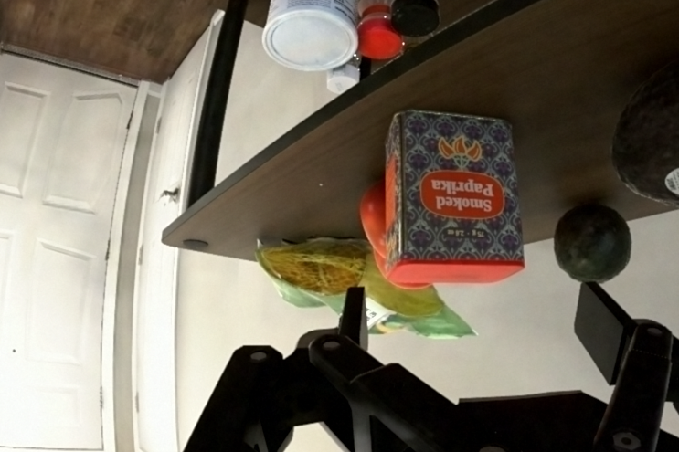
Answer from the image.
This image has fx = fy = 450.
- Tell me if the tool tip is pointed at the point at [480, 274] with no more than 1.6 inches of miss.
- yes
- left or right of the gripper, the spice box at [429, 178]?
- left
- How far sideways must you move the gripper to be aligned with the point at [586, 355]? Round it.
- 8 inches right
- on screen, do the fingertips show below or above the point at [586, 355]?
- above
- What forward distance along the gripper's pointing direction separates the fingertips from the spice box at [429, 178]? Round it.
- ~2 inches
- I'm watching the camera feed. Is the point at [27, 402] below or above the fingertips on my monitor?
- below
